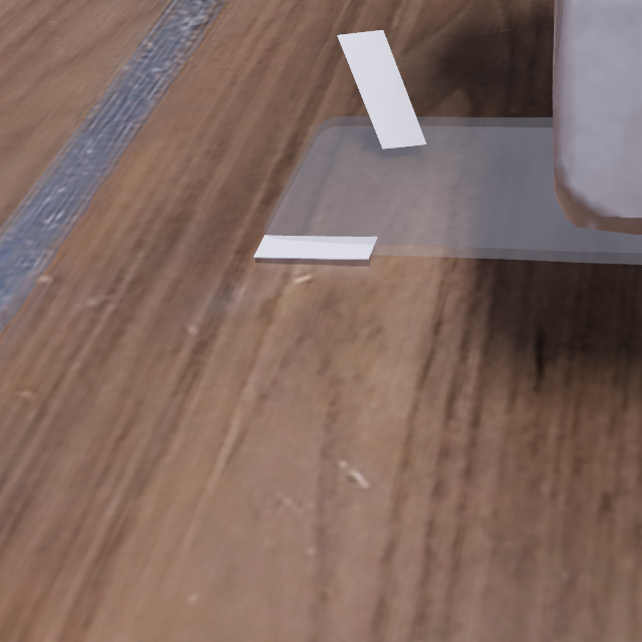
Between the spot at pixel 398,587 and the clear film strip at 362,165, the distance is 136 mm.
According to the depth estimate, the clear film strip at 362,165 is 316 mm from the camera.
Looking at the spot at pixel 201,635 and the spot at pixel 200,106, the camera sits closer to the spot at pixel 201,635.
